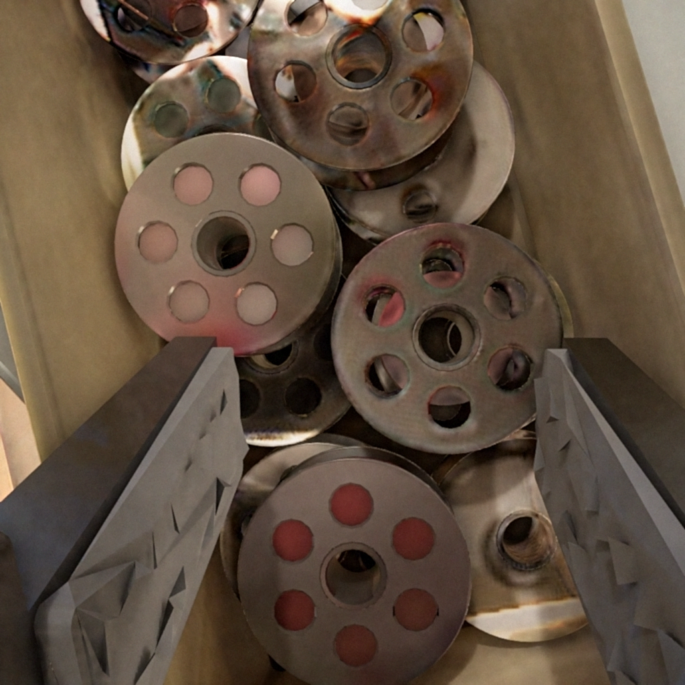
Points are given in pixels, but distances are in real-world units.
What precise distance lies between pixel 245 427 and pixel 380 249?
3.0 cm

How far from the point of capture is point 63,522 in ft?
0.134

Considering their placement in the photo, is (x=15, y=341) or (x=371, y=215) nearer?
(x=15, y=341)

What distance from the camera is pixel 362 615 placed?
7.6 centimetres

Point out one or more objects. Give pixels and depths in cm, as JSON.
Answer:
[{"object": "grey metal bobbin", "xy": [469, 277], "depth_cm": 7.6}, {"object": "red thread bobbin", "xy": [326, 519], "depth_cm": 7.6}]

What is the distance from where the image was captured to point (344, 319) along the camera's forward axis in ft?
0.252

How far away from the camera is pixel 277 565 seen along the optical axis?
77mm

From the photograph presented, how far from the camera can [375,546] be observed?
0.249 ft

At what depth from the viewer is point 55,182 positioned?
0.241 ft

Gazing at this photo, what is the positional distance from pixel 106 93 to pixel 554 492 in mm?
78

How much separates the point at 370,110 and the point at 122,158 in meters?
0.035

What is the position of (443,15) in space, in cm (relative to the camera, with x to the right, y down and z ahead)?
(1.2, -3.7, 7.7)

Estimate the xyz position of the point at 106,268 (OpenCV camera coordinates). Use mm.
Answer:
(-28, -9, 80)

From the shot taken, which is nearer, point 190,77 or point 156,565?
point 156,565

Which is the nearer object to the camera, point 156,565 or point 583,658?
point 156,565

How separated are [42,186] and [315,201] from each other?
0.095ft

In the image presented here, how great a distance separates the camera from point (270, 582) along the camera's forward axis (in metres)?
0.077

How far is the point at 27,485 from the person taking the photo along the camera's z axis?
45 millimetres
